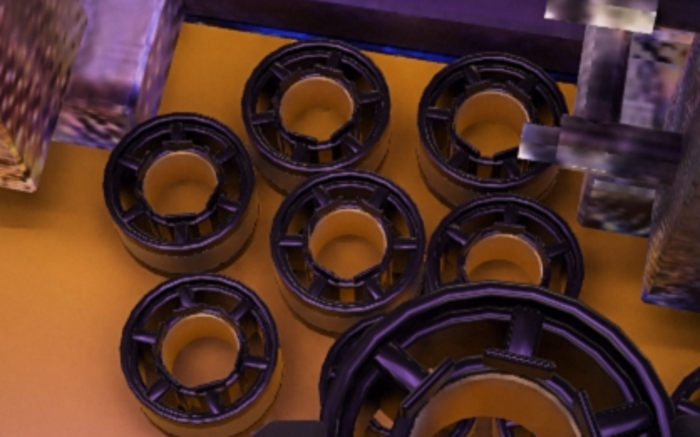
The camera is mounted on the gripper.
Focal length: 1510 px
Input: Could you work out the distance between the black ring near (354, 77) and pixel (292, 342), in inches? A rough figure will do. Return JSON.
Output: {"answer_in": 2}
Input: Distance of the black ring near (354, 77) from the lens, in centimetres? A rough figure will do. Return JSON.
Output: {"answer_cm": 27}
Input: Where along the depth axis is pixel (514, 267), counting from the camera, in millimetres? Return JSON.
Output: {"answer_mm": 261}
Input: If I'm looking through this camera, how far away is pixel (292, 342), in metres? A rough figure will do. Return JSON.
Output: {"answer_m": 0.26}
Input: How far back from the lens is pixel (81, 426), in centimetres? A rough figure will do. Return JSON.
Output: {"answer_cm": 25}
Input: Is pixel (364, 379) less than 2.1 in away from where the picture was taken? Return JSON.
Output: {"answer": false}
